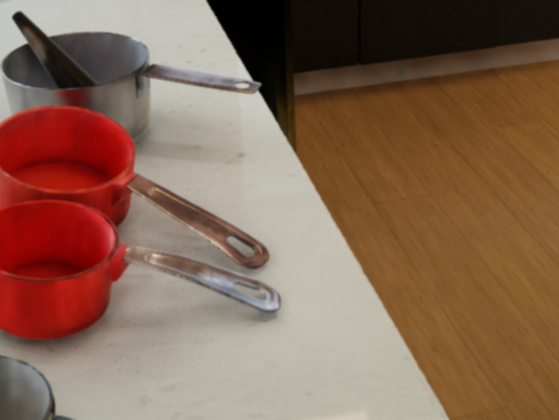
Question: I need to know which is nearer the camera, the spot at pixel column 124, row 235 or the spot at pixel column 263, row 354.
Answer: The spot at pixel column 124, row 235 and the spot at pixel column 263, row 354 differ in depth, and the closer of them is the spot at pixel column 263, row 354.

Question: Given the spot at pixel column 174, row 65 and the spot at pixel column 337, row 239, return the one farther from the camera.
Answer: In terms of distance to the camera, between the spot at pixel column 174, row 65 and the spot at pixel column 337, row 239 the larger belongs to the spot at pixel column 174, row 65.

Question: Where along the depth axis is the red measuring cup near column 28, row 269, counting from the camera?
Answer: The camera sees the red measuring cup near column 28, row 269 at a depth of 50.0 cm.

